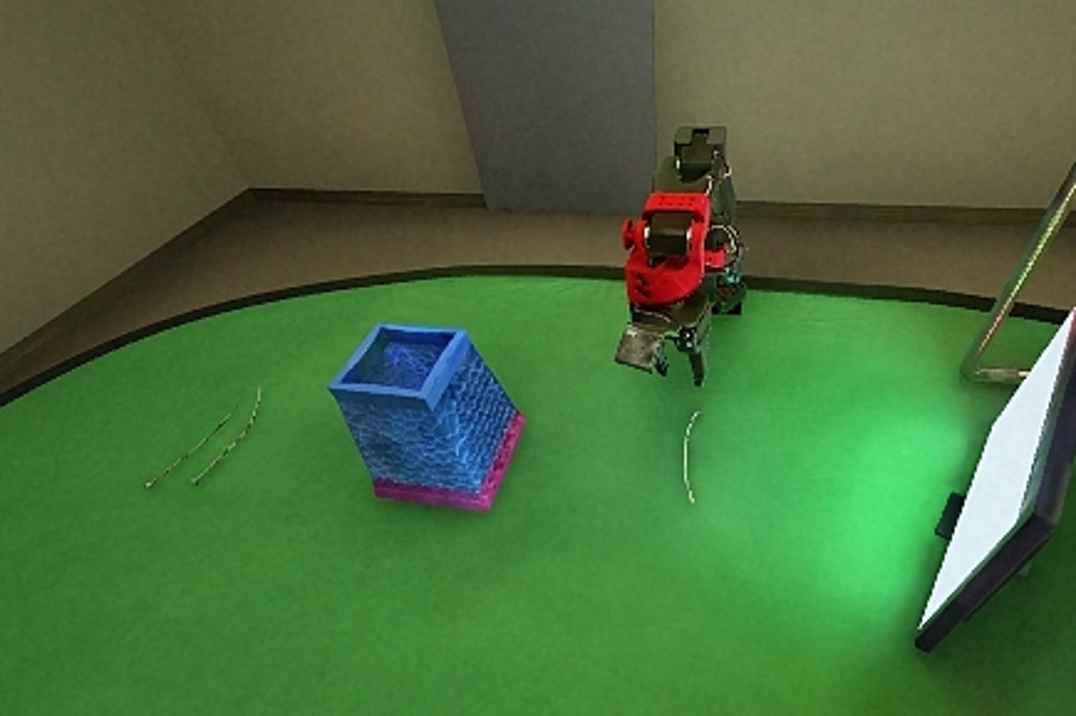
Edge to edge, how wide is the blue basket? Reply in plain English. The width of the blue basket is 19.5cm.
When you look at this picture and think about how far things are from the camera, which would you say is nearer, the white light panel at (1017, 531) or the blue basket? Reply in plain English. For the white light panel at (1017, 531) versus the blue basket, closer to the camera is the white light panel.
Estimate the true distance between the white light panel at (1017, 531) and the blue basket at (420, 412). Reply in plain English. Straight-line distance, the white light panel at (1017, 531) to the blue basket at (420, 412): 42.5cm.
